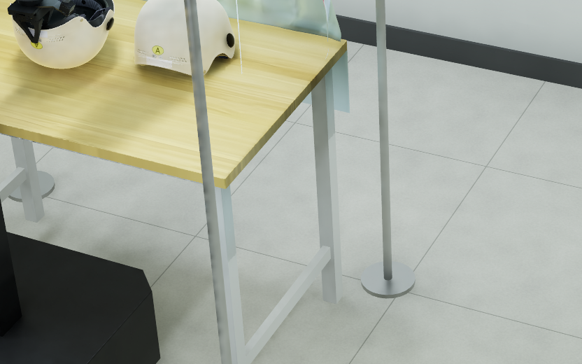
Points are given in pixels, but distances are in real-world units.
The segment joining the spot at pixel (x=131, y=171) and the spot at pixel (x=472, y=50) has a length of 112 cm.
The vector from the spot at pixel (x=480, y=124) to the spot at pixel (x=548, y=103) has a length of 23 cm.
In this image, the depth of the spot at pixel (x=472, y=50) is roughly 517 cm.
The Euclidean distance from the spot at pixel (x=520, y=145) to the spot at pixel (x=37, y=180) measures 136 cm.
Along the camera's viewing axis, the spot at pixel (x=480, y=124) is 494 cm out.
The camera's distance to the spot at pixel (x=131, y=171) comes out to 484 cm.
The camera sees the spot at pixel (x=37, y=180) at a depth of 461 cm.
